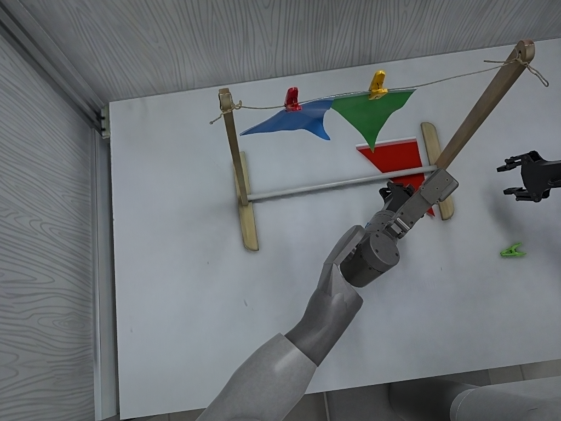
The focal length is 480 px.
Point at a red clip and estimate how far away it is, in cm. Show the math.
Pixel: (288, 101)
Edges: (289, 88), (293, 111)
Apparent span = √((293 - 289)² + (111 - 88)²) = 23 px
Physical span ≈ 2.8 cm
Depth = focal length × physical span / apparent span = 480 × 2.8 / 23 = 58.4 cm
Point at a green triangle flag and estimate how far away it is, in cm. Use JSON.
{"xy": [367, 124], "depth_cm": 76.0}
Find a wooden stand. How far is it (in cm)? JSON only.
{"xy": [517, 68], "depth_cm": 62.2}
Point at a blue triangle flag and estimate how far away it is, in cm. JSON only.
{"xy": [280, 120], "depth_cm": 67.1}
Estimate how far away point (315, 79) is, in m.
1.122
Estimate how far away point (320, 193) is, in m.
1.044
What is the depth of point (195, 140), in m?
1.091
